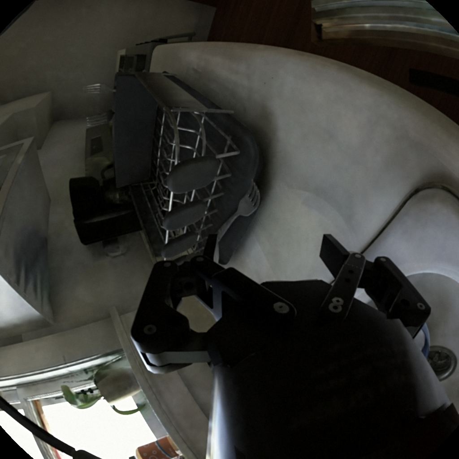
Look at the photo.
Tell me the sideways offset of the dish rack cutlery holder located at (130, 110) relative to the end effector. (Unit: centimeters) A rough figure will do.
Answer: 26 cm left, roughly.
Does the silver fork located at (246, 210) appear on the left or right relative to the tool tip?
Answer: Going by the photo, left.
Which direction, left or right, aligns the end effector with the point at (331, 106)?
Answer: Looks like right.
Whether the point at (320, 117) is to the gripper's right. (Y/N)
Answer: Y.
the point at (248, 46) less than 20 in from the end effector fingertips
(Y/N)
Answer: Y.
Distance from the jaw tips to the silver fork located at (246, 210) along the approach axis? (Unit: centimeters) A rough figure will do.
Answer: 11 cm forward.
